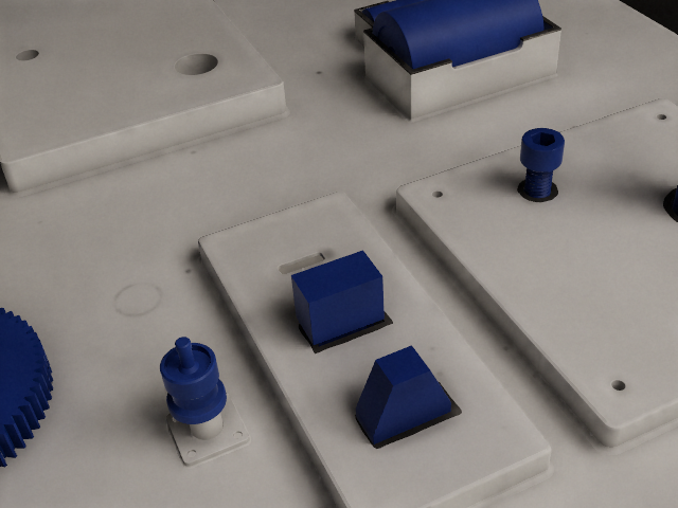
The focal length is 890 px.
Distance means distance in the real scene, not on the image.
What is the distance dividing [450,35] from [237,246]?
119 millimetres

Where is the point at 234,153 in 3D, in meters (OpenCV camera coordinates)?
(-0.038, -0.037, 0.325)

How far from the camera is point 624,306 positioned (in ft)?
0.80

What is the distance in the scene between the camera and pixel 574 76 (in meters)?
0.35

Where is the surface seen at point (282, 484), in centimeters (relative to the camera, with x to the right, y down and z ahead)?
(-1.4, 5.6, 21.7)

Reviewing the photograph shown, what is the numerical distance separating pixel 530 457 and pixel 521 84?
7.19 inches

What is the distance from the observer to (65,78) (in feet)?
1.14

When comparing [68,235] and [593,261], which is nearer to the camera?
[593,261]

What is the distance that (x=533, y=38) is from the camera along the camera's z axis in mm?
337

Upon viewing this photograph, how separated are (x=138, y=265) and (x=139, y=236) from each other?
1.4 cm

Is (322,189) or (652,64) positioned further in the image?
(652,64)

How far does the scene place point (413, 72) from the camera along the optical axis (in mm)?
322

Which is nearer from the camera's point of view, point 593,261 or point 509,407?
point 509,407

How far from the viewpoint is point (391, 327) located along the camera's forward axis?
24.3 centimetres

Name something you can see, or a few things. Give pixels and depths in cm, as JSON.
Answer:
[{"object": "small blue block", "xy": [398, 396], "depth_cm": 20.6}, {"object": "small blue fastener", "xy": [536, 160], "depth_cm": 26.9}, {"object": "small blue stepped cylinder", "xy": [201, 396], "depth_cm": 21.2}]

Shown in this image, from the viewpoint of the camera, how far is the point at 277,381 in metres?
0.23

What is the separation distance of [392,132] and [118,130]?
9.9 centimetres

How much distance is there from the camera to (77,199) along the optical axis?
1.016 ft
